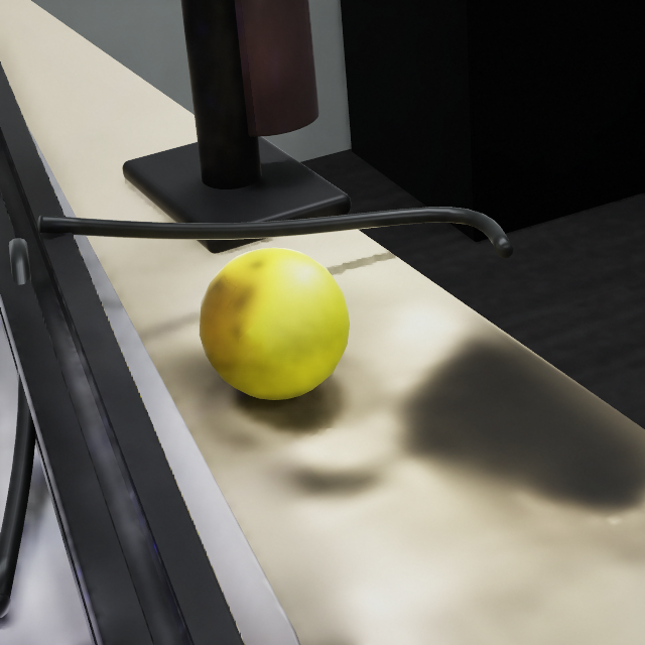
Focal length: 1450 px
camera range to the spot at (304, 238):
49.5 cm
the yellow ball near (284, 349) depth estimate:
38.3 cm
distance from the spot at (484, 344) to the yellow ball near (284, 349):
7.3 cm
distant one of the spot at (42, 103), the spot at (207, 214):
the spot at (42, 103)
